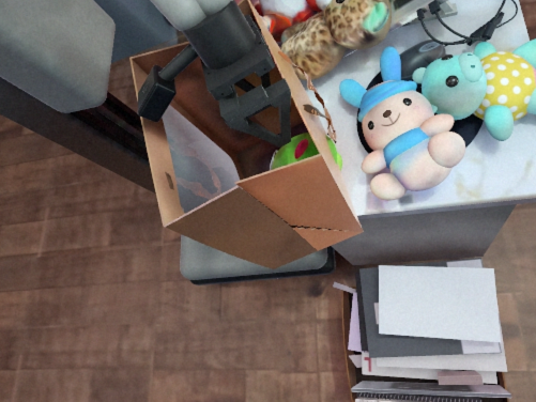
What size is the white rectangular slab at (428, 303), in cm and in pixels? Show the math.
Actual span ≈ 26.2 cm
Edge pixels: (378, 302), (497, 305)
Span in the image = √((497 - 378)² + (305 - 302)²) = 119 px
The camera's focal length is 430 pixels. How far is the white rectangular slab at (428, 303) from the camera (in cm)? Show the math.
Depth = focal length × actual span / span in the image = 430 × 26.2 / 119 = 94.7 cm
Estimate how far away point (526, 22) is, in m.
1.482
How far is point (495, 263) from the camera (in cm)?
126.2
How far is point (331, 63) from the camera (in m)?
0.703
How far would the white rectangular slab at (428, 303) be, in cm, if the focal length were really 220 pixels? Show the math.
Depth = focal length × actual span / span in the image = 220 × 26.2 / 119 = 48.4 cm
